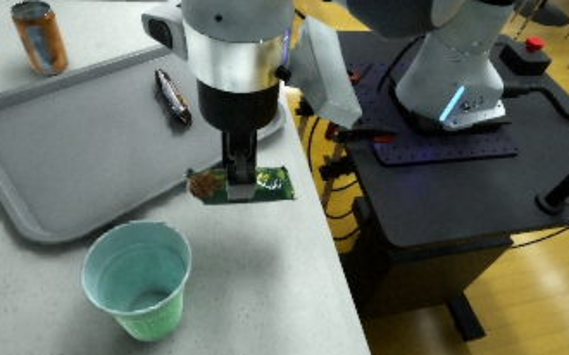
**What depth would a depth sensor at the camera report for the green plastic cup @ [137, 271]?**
I'd estimate 437 millimeters.

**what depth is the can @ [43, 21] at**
Roughly 617 millimeters.

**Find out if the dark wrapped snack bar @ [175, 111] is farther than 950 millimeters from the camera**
No.

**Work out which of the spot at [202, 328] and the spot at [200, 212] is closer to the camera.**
The spot at [202, 328] is the nearer one.

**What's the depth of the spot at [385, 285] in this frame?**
Somewhere near 1025 millimeters.

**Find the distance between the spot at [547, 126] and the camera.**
Maybe 831 millimeters.

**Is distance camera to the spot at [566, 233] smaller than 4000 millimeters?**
Yes.

